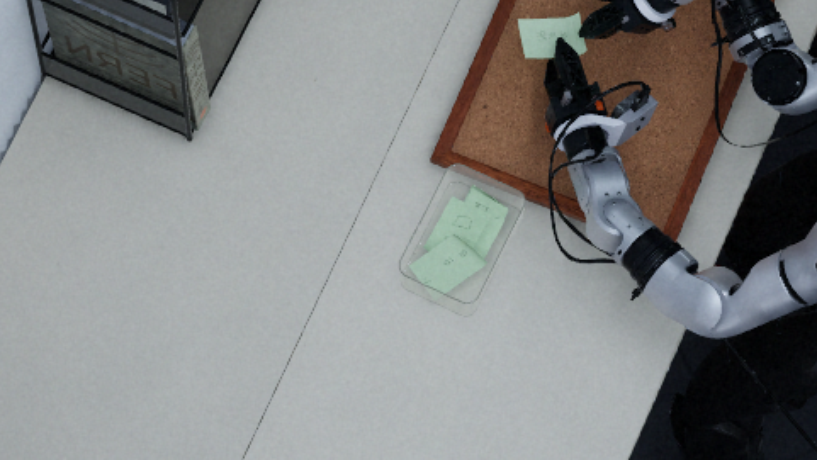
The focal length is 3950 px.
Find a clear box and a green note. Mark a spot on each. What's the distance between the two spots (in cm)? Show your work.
Clear box: pixel (466, 304), depth ≈ 445.8 cm
Green note: pixel (474, 219), depth ≈ 454.2 cm
Difference across the image ≈ 9.3 cm
Depth difference = 454.2 - 445.8 = 8.4 cm
Straight-line distance = sqrt(difference across the image^2 + depth difference^2) = sqrt(9.3^2 + 8.4^2) = 12.5 cm
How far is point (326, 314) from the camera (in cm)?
451.0
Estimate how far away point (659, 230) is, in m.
4.37
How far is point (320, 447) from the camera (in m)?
4.45
